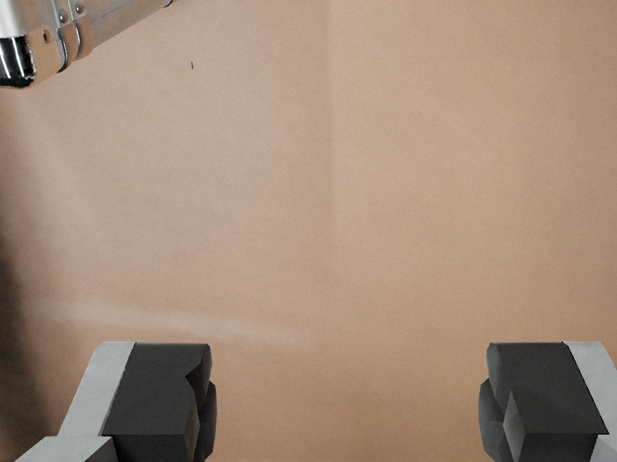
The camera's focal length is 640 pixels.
if the hand moves 100 mm straight ahead, does it still fall short of pixel (381,215)
Reply YES or NO.
YES
Distance of pixel (285,81) from the gripper fingertips in millimeters? Reply in plain English.
The gap is 314 mm.
left or right of the gripper, pixel (381,215)? Reply in plain English.
Right for pixel (381,215).
